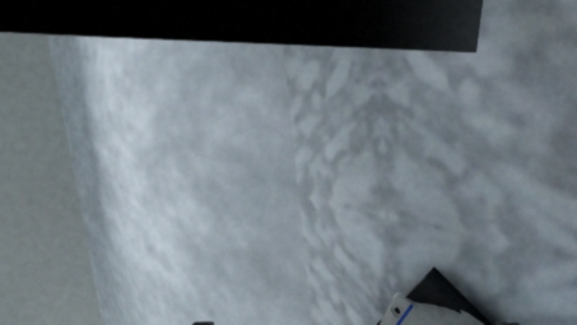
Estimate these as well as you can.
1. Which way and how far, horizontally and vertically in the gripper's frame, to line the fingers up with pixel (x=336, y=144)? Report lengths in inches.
0.3 in right, 5.1 in down
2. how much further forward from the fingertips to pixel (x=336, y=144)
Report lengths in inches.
13.1 in
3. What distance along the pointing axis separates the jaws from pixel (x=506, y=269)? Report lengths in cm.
16.4 cm
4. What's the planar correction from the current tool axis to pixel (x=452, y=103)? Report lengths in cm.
13.1 cm right, 3.0 cm down
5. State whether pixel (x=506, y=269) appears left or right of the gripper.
Right
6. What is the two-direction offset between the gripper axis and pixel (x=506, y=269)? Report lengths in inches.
7.2 in right, 7.3 in down
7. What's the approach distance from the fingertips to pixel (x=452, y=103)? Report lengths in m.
0.251 m
